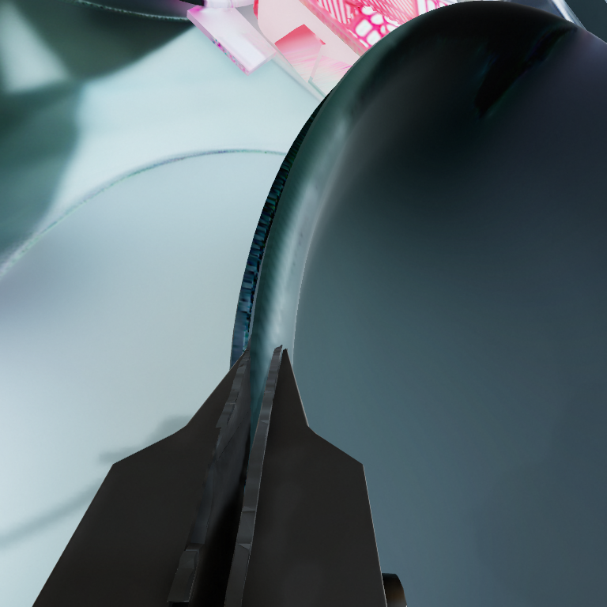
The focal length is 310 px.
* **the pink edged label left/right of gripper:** left
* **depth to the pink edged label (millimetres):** 193
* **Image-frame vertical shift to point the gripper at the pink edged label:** up
